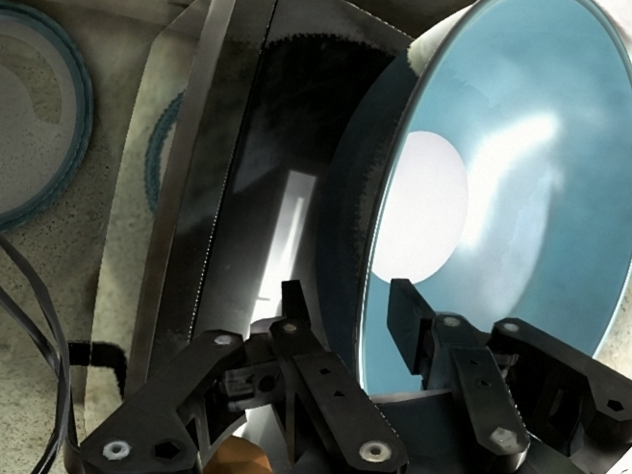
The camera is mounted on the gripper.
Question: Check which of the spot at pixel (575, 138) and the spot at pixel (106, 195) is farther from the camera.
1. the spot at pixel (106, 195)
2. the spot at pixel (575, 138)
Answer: 1

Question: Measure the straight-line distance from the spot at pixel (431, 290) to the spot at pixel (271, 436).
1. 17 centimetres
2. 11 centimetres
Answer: 1

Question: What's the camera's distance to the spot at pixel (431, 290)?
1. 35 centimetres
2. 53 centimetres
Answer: 1

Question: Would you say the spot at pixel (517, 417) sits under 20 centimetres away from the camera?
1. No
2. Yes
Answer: 2

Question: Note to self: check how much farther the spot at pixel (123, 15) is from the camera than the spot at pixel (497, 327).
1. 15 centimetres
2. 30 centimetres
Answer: 2

